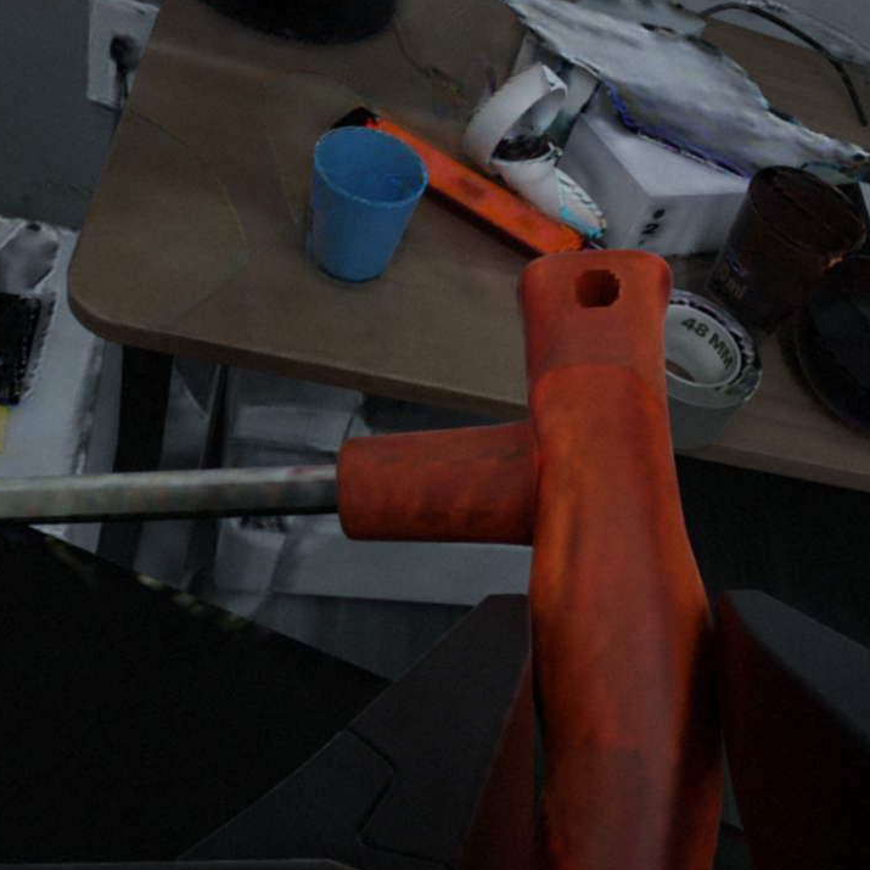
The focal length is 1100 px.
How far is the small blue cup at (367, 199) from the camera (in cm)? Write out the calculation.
Real size ≈ 10.6 cm
Edge pixels: (359, 284), (374, 129)
Apparent size = √((374 − 359)² + (284 − 129)²) = 156 px
Distance from the camera = focal length × real size ÷ apparent size = 1100 × 10.6 ÷ 156 = 74.7 cm
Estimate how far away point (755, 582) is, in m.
1.699
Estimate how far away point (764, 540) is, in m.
1.757
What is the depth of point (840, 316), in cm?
91.6
